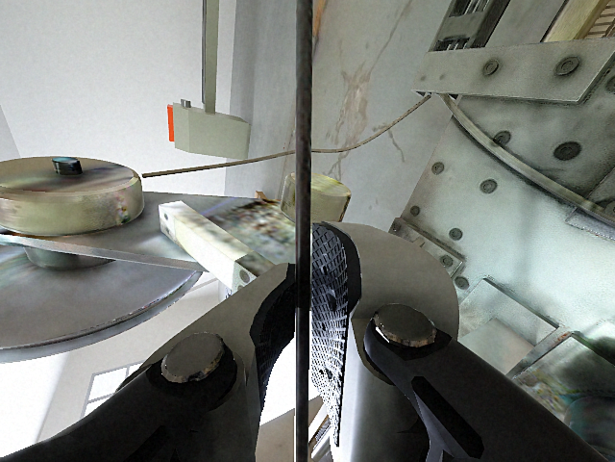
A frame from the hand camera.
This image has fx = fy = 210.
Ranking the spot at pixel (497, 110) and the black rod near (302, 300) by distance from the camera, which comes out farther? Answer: spot at pixel (497, 110)
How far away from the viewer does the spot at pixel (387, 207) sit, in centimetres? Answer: 125.7
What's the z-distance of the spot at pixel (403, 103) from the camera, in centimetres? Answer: 114.8
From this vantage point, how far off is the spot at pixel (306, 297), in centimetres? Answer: 8.1
